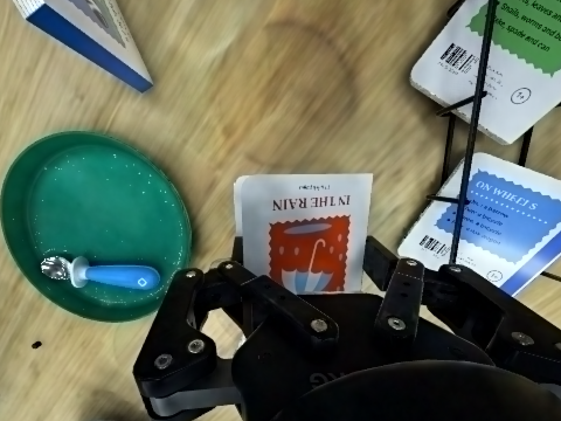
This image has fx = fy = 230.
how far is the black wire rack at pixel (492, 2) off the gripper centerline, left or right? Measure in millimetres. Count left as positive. -102
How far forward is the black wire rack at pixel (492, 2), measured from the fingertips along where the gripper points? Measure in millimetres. 14
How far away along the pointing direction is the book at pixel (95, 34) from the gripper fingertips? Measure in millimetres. 23
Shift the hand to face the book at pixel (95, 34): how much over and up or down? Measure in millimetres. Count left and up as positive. (128, 128)
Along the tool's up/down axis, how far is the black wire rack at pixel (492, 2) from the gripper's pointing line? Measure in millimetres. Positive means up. 141
